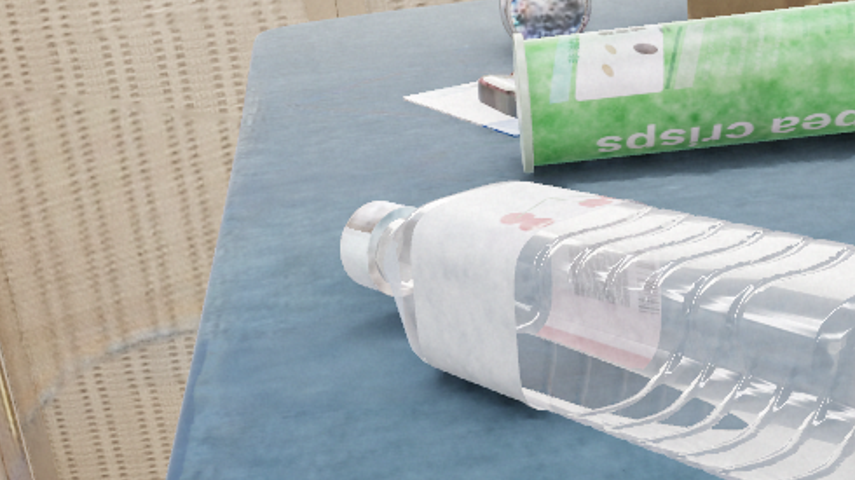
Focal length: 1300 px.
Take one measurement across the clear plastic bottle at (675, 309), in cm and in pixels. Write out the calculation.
Physical span ≈ 7.0 cm
Opposite edges: (647, 450), (694, 216)
Apparent span = √((694 − 647)² + (450 − 216)²) = 239 px
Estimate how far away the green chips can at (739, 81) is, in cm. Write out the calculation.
Physical span ≈ 6.2 cm
Opposite edges: (733, 16), (745, 142)
Apparent span = √((745 − 733)² + (142 − 16)²) = 127 px
Distance from the camera = focal length × physical span / apparent span = 1300 × 6.2 / 127 = 63.5 cm
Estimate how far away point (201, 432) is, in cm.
42.5
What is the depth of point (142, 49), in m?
1.691
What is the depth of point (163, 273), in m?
1.813
